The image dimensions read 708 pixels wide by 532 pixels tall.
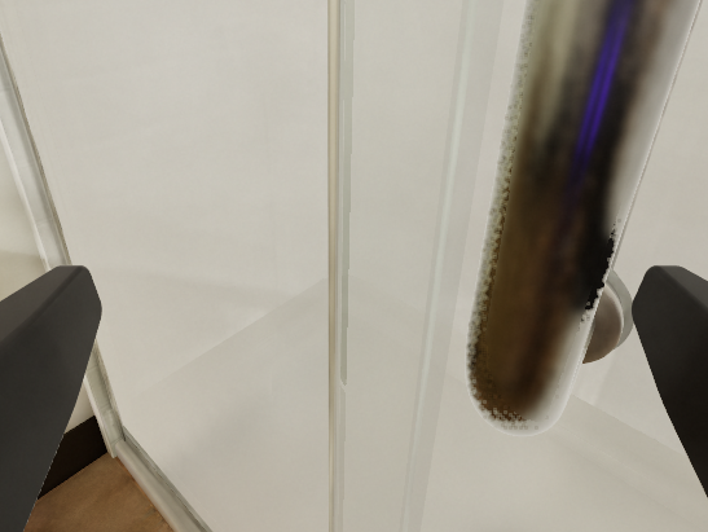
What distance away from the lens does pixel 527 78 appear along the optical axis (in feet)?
0.204

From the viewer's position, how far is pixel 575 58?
0.186ft

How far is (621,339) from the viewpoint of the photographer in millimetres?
144

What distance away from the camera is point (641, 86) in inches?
2.25

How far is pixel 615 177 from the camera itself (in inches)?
2.52

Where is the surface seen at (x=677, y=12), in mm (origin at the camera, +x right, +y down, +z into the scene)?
(34, -27, 53)

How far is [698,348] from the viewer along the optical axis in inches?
2.80

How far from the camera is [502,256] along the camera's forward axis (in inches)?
2.99

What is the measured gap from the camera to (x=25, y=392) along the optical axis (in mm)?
66

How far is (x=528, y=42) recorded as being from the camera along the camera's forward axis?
0.199ft
